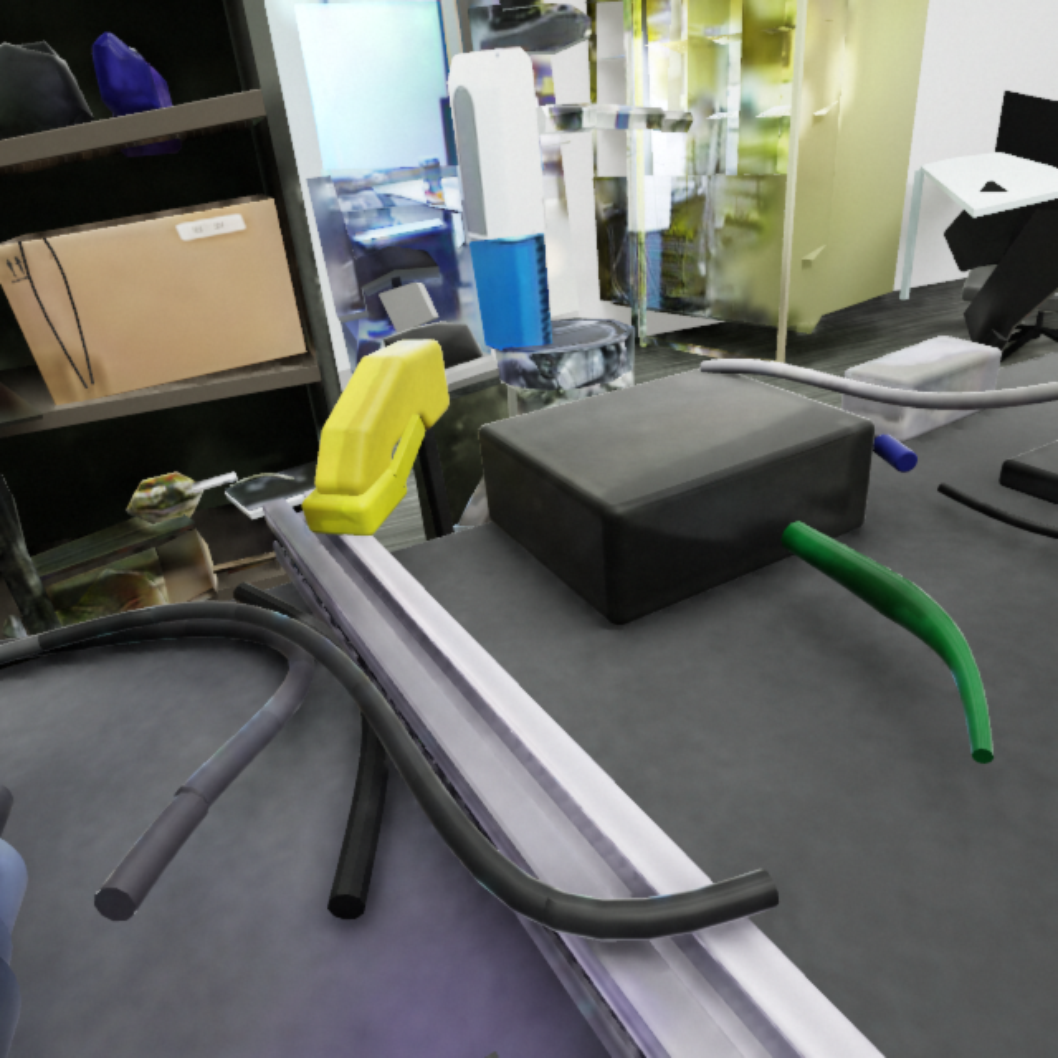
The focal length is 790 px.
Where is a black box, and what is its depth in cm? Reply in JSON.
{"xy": [579, 496], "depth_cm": 24.4}
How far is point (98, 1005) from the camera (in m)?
0.155
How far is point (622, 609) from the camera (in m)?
0.246
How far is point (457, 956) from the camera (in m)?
0.157
